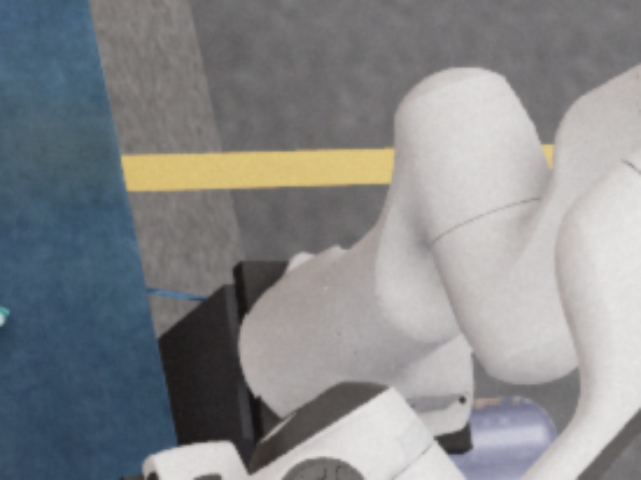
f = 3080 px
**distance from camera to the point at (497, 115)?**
2.37 meters.

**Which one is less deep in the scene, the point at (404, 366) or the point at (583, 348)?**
The point at (583, 348).

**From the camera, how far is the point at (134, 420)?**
2.60 meters.

